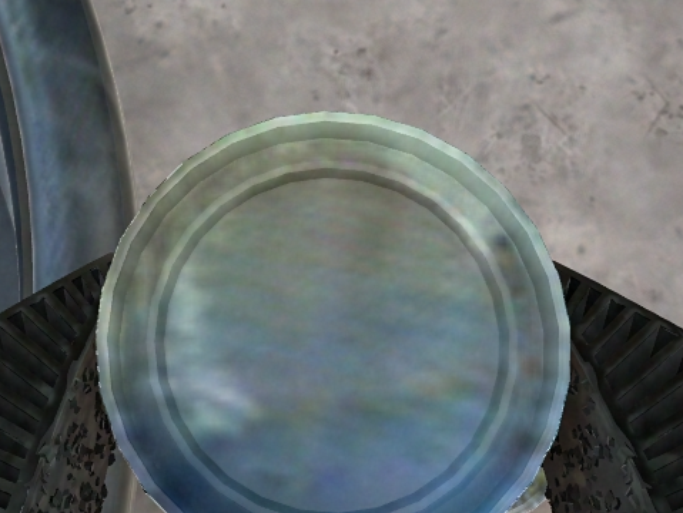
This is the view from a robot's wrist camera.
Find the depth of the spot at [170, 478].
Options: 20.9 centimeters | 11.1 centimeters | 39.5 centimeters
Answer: 11.1 centimeters
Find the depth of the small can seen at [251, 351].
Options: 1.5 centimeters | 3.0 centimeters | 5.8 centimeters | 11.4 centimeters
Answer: 11.4 centimeters
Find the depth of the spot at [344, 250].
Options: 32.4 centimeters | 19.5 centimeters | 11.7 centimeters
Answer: 11.7 centimeters
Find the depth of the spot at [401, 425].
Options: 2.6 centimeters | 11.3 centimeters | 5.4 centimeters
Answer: 11.3 centimeters
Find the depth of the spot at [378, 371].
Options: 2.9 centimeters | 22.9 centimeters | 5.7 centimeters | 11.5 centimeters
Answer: 11.5 centimeters
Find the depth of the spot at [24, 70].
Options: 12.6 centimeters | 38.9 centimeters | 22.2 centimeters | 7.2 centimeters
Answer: 22.2 centimeters
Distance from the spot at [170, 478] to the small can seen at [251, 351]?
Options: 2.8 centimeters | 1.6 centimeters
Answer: 1.6 centimeters
